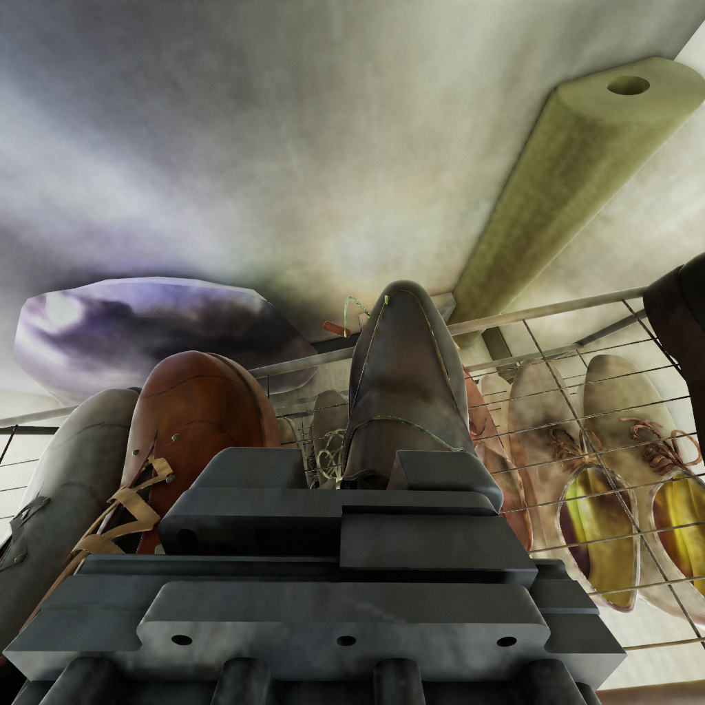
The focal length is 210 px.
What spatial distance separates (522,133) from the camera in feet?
0.968

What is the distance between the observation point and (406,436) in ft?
0.400

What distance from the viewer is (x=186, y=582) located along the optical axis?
28mm

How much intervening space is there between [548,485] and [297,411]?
664mm

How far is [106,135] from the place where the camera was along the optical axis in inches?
8.87

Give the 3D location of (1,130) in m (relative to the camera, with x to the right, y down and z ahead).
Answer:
(-0.344, -0.218, 0.209)

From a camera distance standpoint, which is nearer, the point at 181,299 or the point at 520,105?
the point at 520,105

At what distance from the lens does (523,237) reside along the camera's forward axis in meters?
0.358

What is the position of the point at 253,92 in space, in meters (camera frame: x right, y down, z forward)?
(-0.101, -0.265, 0.218)

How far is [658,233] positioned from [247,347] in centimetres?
68.6

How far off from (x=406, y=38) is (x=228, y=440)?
1.303ft

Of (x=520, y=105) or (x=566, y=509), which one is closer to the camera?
(x=520, y=105)

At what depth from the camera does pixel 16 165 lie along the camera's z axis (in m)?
0.232

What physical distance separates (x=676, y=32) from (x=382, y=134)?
33.3cm

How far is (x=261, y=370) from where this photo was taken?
25.4 cm

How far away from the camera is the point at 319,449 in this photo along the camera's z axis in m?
0.343

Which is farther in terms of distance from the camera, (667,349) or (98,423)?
(667,349)
